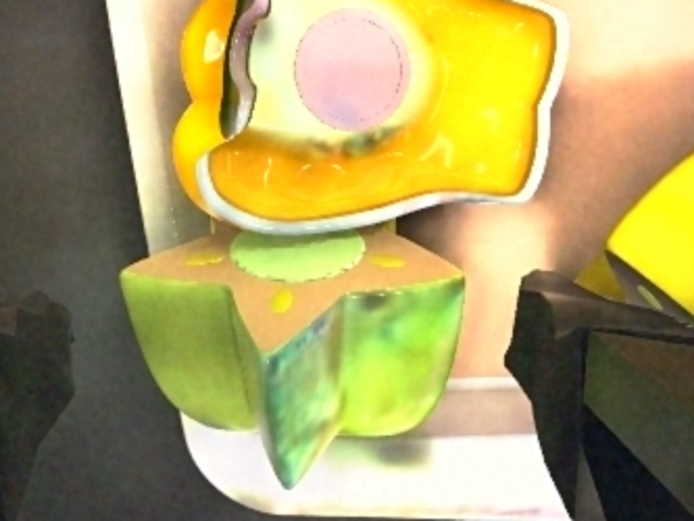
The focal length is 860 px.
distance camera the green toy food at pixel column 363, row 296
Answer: 114 mm
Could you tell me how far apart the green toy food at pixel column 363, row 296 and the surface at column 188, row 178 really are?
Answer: 29 mm
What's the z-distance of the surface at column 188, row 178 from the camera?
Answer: 118 mm
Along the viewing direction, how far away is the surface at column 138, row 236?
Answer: 152 mm
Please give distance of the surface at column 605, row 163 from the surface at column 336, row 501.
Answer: 74 mm
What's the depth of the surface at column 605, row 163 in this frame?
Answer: 145 mm
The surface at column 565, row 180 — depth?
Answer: 146 mm
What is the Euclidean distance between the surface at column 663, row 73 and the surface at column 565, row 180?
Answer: 24 mm
